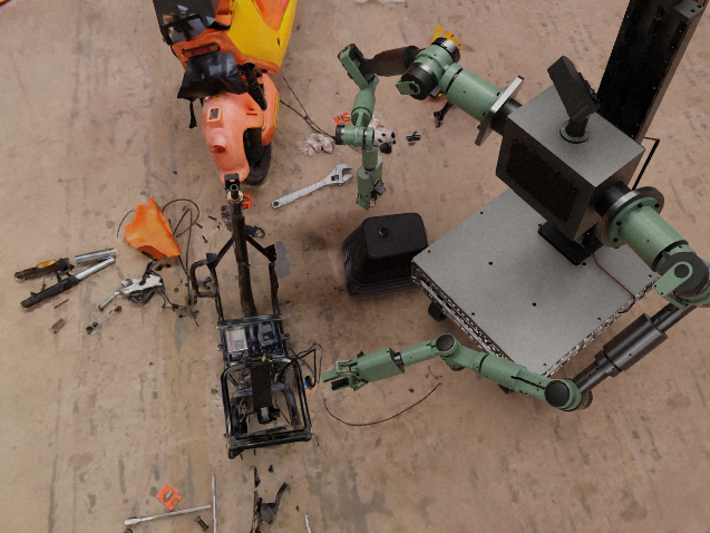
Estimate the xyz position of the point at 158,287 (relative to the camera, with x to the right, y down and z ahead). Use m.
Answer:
(-0.726, 0.076, 2.560)

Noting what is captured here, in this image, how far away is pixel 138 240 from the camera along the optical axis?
2658 mm

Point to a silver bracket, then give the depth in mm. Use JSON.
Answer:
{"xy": [145, 291], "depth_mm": 2565}

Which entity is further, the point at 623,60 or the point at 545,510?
the point at 545,510

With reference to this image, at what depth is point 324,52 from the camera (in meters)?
3.182

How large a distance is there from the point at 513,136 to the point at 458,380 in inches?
39.43

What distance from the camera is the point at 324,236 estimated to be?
2.680m

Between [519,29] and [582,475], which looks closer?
[582,475]

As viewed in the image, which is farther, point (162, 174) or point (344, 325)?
point (162, 174)

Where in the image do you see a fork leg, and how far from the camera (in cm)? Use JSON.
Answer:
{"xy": [38, 272], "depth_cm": 262.3}

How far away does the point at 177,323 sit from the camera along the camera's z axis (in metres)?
2.523

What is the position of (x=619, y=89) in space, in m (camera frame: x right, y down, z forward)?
(0.641, -0.429, 1.680)

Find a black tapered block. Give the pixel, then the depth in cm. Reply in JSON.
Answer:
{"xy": [376, 270], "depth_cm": 241.6}

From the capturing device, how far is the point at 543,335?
2.037 meters

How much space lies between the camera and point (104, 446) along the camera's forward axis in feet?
7.569

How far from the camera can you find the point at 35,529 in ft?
7.168

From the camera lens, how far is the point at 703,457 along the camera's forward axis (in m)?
2.197

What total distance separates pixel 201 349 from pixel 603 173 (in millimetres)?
1530

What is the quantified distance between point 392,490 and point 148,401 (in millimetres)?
883

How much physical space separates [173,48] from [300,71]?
78.7 cm
